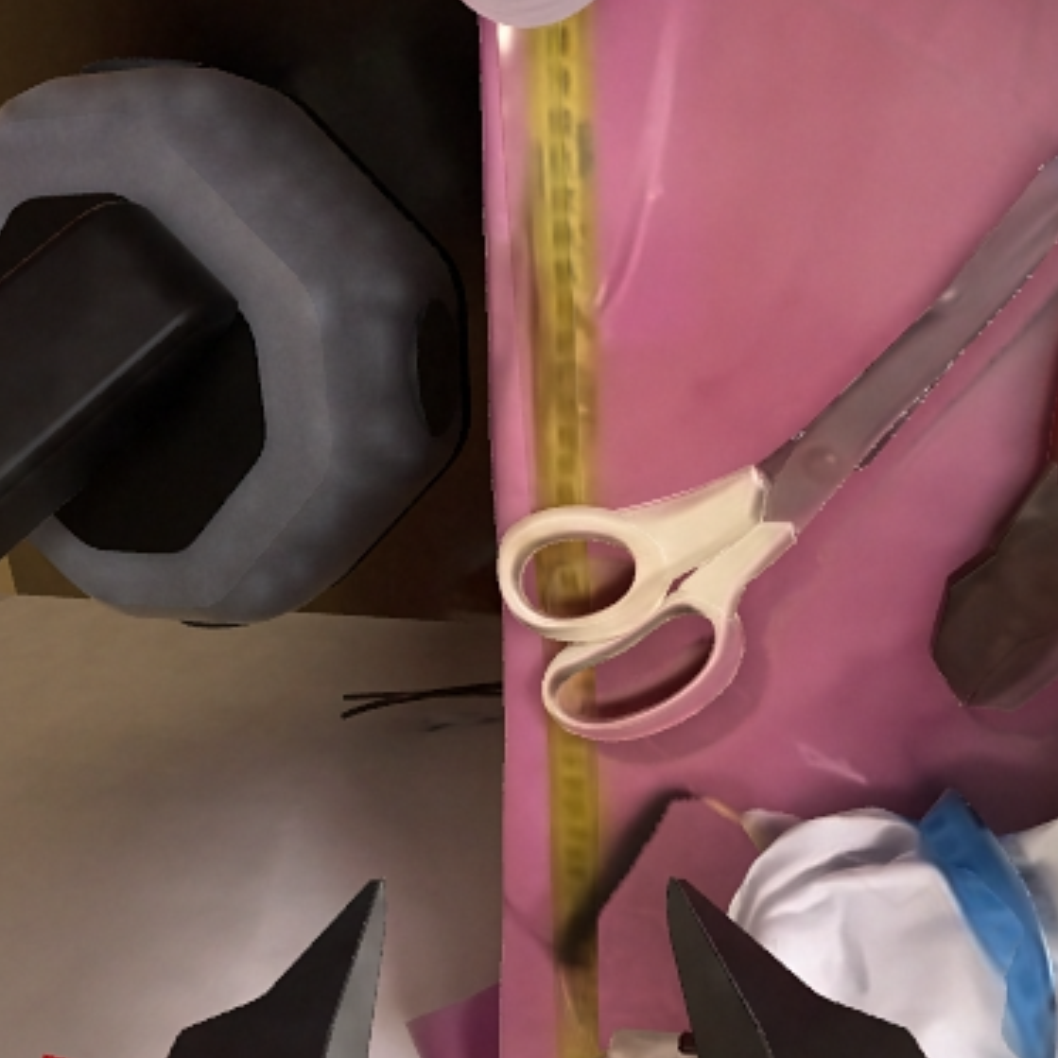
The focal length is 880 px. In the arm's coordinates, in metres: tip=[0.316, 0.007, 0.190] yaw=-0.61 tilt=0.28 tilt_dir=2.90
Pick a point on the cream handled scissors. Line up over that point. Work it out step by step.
Cream handled scissors: pixel (772, 494)
Spot straight below the gripper: (666, 506)
Offset right in the picture ≈ 0.032 m
Offset up in the picture ≈ 0.005 m
Picture right, in the arm's axes = (cos(yaw), sin(yaw)) = (cos(-0.61), sin(-0.61)) = (0.820, -0.573)
Picture up, in the arm's axes = (-sin(yaw), cos(yaw)) = (0.573, 0.820)
Move = offset right · picture right + offset up · picture up = 0.032 · (0.820, -0.573) + 0.005 · (0.573, 0.820) = (0.029, -0.014) m
Goal = tip + move = (0.316, 0.007) + (0.029, -0.014) = (0.345, -0.007) m
Length of the move = √(0.029² + (-0.014)²) = 0.032 m
Lined up before the move (within 0.02 m)? 0.032 ≥ 0.02, so no
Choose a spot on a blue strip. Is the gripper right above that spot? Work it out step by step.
Blue strip: pixel (1036, 1005)
Spot straight below the gripper: (666, 506)
Offset right in the picture ≈ 0.111 m
Offset up in the picture ≈ -0.110 m
Picture right, in the arm's axes = (cos(yaw), sin(yaw)) = (cos(-0.61), sin(-0.61)) = (0.820, -0.573)
Picture up, in the arm's axes = (-sin(yaw), cos(yaw)) = (0.573, 0.820)
Move = offset right · picture right + offset up · picture up = 0.111 · (0.820, -0.573) + (-0.110) · (0.573, 0.820) = (0.028, -0.154) m
Goal = tip + move = (0.316, 0.007) + (0.028, -0.154) = (0.344, -0.147) m
Length of the move = √(0.028² + (-0.154)²) = 0.157 m
Lined up (within 0.02 m)? 0.157 ≥ 0.02, so no
